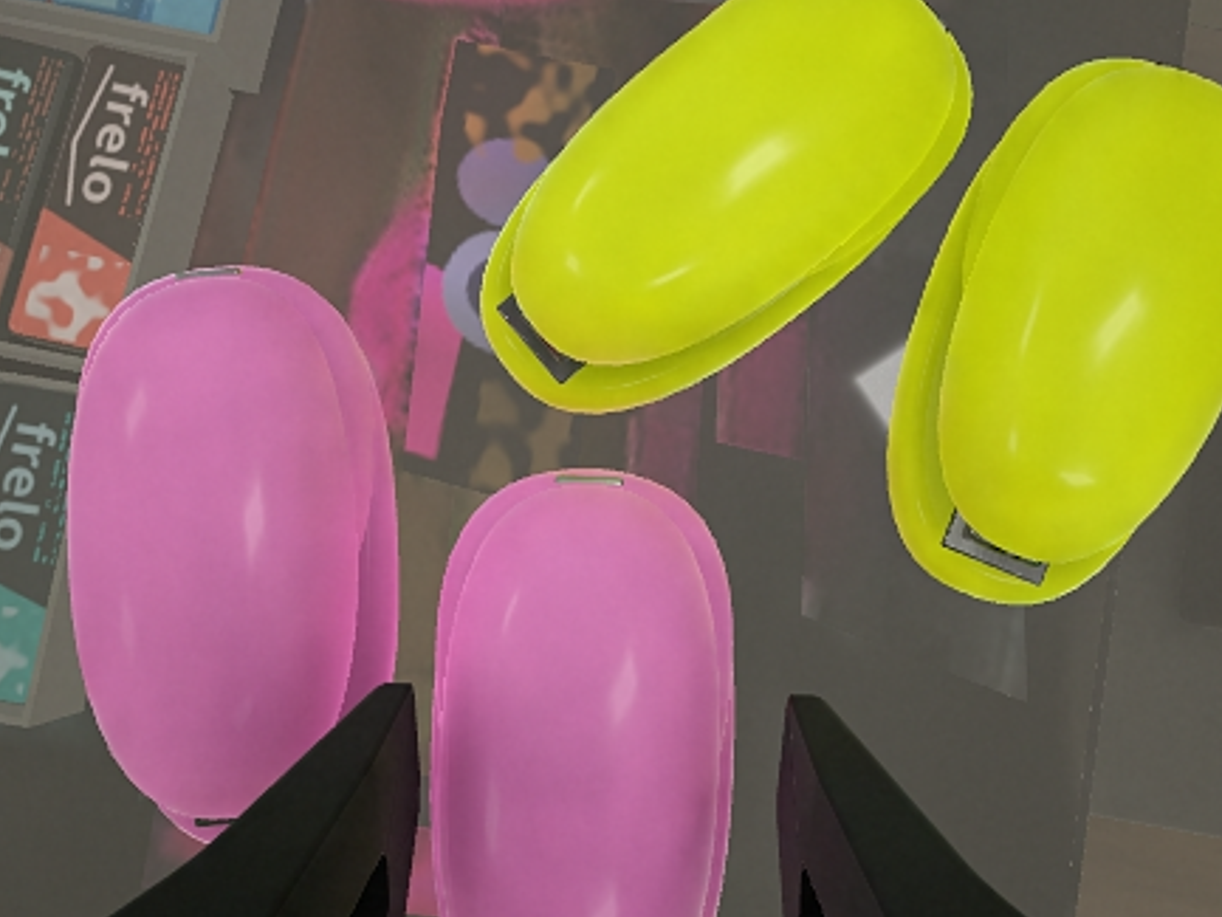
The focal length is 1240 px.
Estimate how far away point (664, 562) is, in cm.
11.6
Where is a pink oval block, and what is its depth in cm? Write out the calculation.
Position in the image: (568, 723)
Endpoints: (432, 719), (733, 719)
Apparent size = 733 - 432 = 301 px
Real size: about 2.9 cm
Depth = focal length * real size / apparent size = 1240 * 2.9 / 301 = 11.9 cm
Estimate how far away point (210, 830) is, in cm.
12.5
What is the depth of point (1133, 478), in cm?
11.4
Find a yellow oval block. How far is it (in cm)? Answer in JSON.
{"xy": [766, 213], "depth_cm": 11.7}
